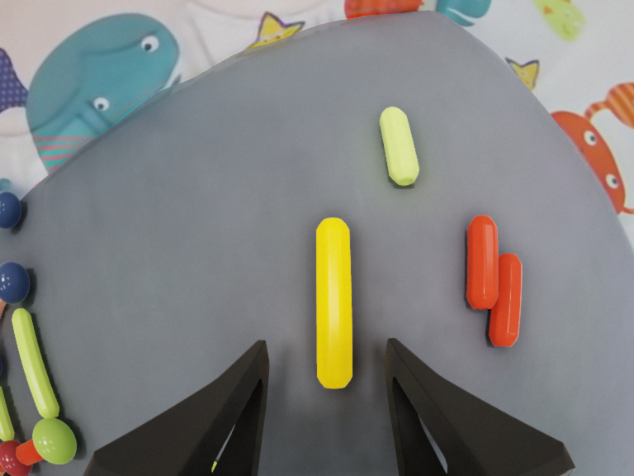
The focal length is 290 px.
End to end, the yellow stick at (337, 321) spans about 8.7 centimetres.
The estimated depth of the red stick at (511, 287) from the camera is 13.8 centimetres.
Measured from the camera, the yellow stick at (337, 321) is 13.7 centimetres away.
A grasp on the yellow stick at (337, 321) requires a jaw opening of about 1.8 centimetres.
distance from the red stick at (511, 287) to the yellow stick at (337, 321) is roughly 10.0 centimetres
